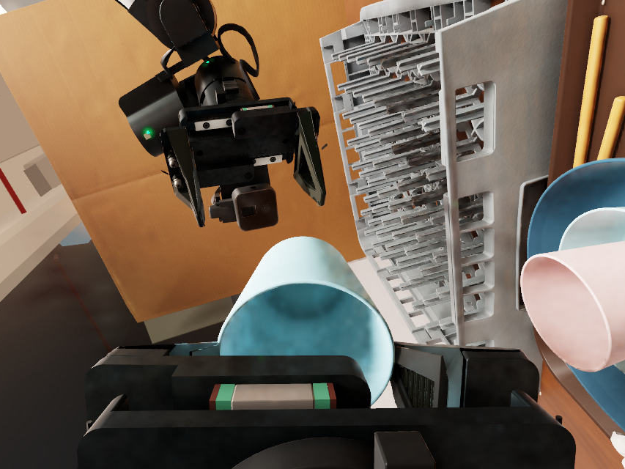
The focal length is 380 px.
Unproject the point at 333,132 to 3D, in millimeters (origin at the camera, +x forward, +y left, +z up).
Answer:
(977, -53, 262)

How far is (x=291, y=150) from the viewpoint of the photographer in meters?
0.358

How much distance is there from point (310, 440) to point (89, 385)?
0.062 m

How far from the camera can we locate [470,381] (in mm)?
107

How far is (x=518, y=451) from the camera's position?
3.13 inches

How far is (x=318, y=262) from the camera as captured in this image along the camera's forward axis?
17.4 cm

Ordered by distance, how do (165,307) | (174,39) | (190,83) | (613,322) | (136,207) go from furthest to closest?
1. (165,307)
2. (136,207)
3. (190,83)
4. (174,39)
5. (613,322)

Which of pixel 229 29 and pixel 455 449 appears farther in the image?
pixel 229 29

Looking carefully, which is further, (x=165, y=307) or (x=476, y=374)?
(x=165, y=307)

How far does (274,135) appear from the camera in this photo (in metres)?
0.338

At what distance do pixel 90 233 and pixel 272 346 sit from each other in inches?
37.51

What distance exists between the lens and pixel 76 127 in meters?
0.871

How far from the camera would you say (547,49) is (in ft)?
1.005

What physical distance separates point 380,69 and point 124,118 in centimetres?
60.6

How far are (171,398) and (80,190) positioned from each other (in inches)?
39.76

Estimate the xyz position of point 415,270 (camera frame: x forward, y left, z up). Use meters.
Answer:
(0.778, -0.206, -0.071)

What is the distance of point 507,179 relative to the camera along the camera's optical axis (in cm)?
35.5
